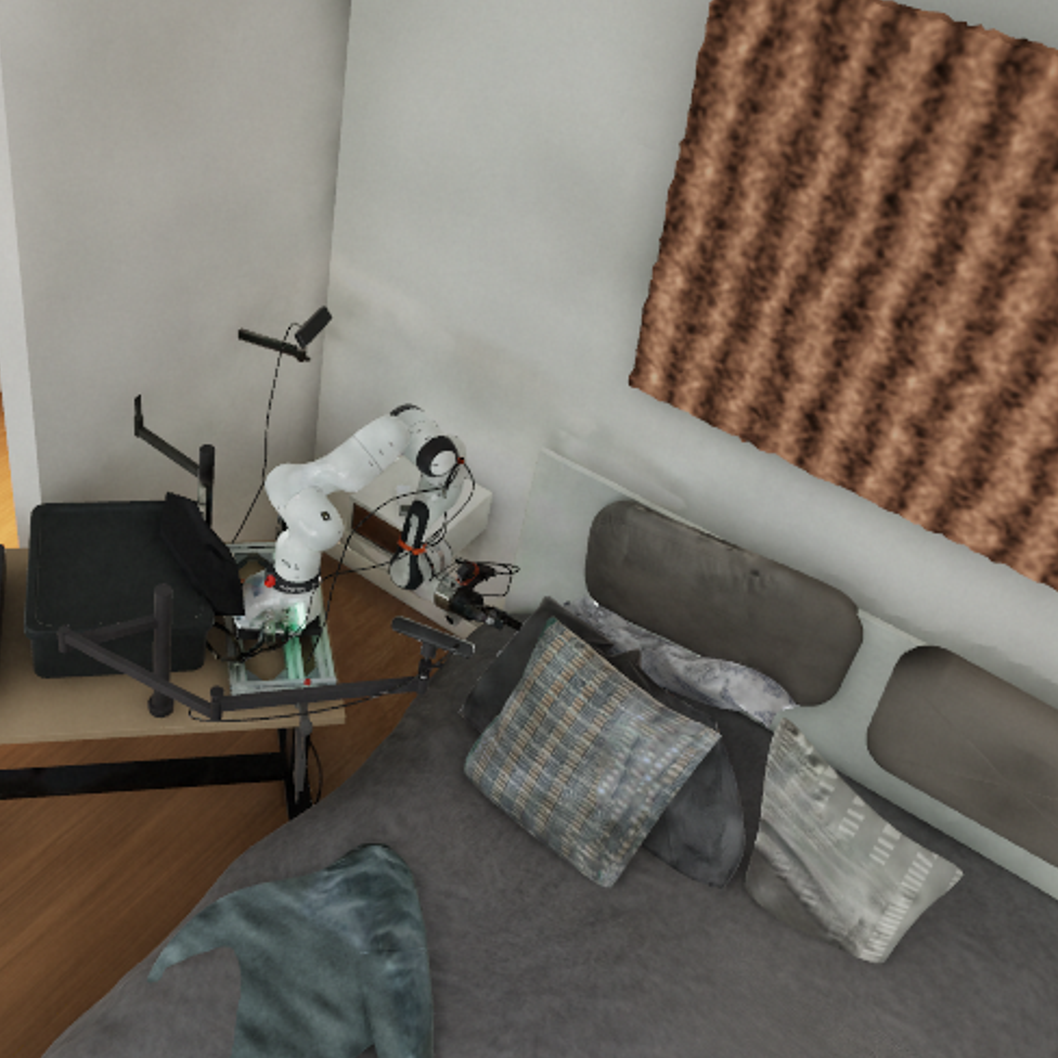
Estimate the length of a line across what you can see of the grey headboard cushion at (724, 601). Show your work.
Actual span ≈ 69.6 cm
Endpoints: (589, 535), (851, 663)
Span in pixels = √((851 − 589)² + (663 − 535)²) = 292 px
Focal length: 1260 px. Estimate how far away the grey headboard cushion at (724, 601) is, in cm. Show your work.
Distance = focal length × actual span / span in pixels = 1260 × 69.6 / 292 = 300.3 cm
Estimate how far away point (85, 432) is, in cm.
323.3
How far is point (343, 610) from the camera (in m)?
4.227
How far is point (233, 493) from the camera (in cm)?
394.2
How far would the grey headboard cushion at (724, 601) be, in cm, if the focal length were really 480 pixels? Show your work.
Distance = focal length × actual span / span in pixels = 480 × 69.6 / 292 = 114.4 cm
